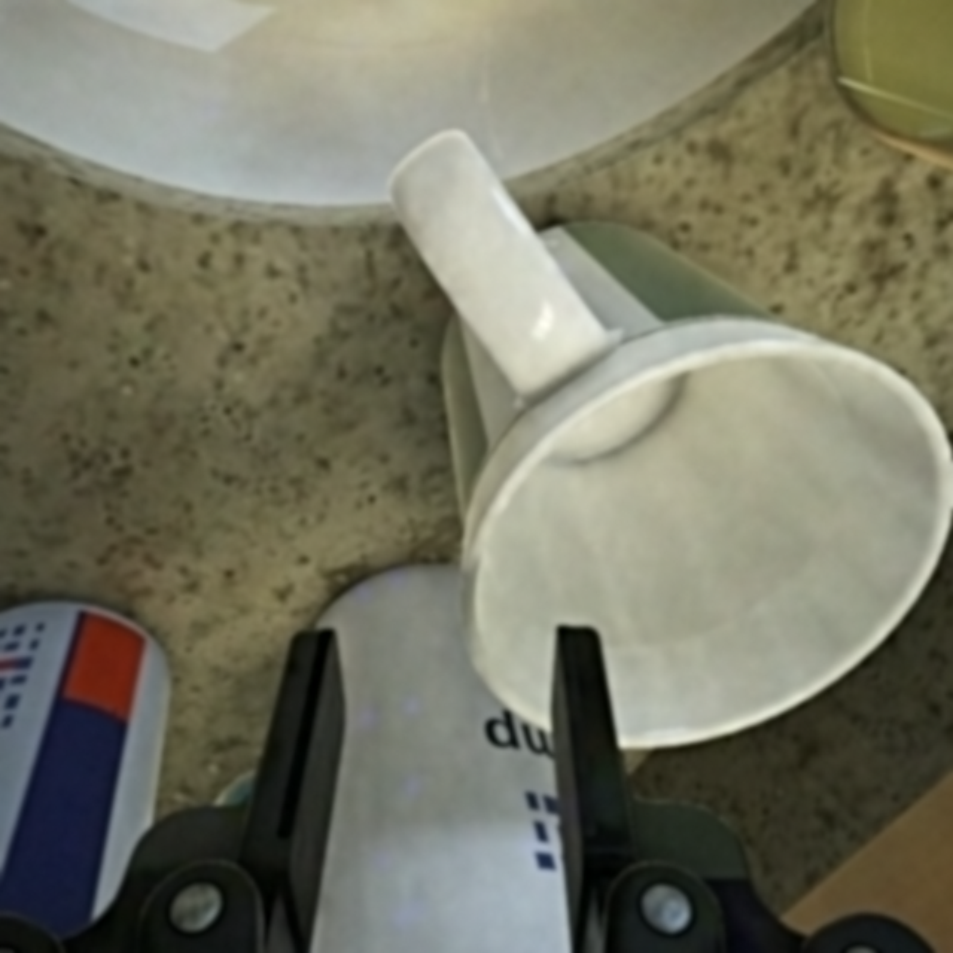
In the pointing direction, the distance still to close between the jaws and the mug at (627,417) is 121 mm.
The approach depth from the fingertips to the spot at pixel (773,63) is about 141 mm.
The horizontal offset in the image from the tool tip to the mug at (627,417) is 48 mm right.
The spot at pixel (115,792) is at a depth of 219 mm.
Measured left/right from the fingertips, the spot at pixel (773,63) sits 78 mm right.
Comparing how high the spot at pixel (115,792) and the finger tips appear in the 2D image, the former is lower.
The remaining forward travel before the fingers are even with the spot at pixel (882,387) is 34 mm.
